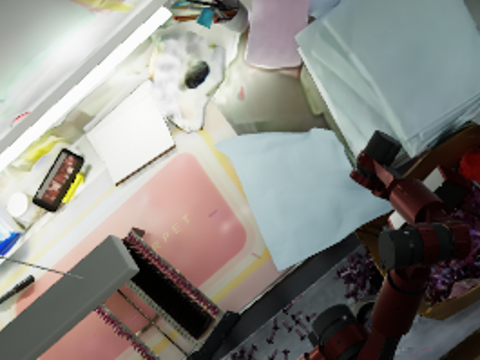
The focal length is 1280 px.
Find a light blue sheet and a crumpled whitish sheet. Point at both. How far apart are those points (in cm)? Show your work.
Light blue sheet: pixel (303, 217), depth ≈ 271.1 cm
Crumpled whitish sheet: pixel (183, 105), depth ≈ 291.8 cm
Offset in the image plane ≈ 33.9 cm
Depth offset = 291.8 - 271.1 = 20.7 cm
Distance = √(offset in the image plane² + depth offset²) = √(33.9² + 20.7²) = 39.7 cm
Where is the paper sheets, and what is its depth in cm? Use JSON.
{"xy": [384, 51], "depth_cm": 266.0}
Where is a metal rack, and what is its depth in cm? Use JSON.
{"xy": [122, 330], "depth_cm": 277.3}
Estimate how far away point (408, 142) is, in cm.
258.4
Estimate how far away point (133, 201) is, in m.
2.943
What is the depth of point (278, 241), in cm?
272.6
